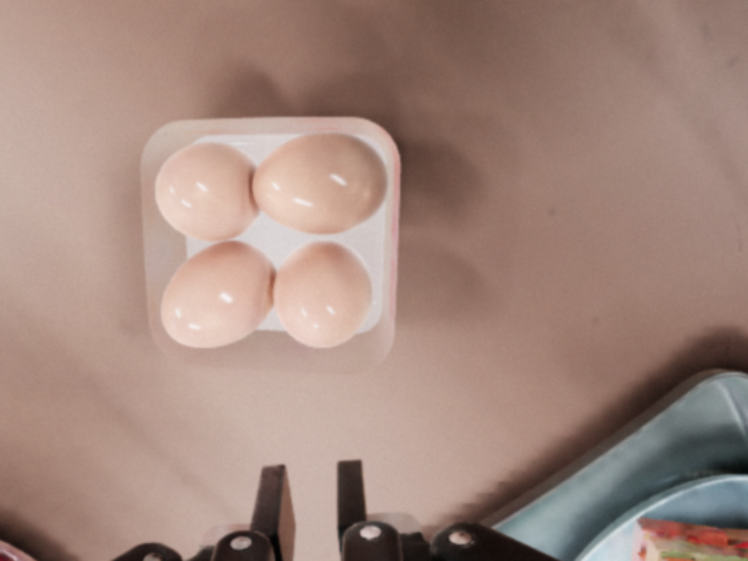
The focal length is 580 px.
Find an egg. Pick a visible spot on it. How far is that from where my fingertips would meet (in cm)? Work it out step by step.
Where the fingertips would meet: at (316, 496), depth: about 16.1 cm
Egg: at (338, 162), depth: about 19.7 cm
Ahead = object depth - fingertip depth = 19.7 - 16.1 = 3.6 cm
Right of the fingertips: about 0.7 cm
Down from the fingertips: about -10.5 cm
Straight-line distance = sqrt(ahead^2 + right^2 + down^2) = sqrt(3.6^2 + 0.7^2 + (-10.5)^2) = 11.1 cm
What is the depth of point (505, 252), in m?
0.25
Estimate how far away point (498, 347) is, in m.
0.26
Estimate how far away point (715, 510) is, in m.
0.26
